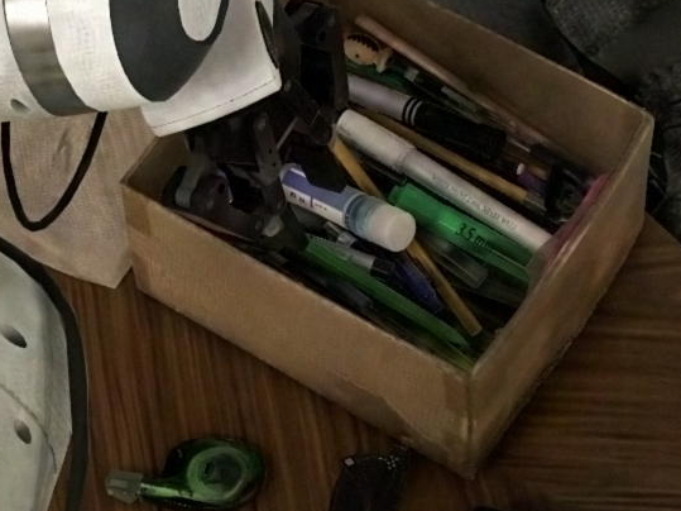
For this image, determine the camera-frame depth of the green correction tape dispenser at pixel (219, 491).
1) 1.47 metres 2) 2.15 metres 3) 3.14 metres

1

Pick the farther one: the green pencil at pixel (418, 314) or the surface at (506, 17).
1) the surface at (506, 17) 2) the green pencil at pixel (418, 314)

1

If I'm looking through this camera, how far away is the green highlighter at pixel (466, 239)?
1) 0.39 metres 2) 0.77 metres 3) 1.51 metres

3

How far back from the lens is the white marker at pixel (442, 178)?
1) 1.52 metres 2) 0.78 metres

1

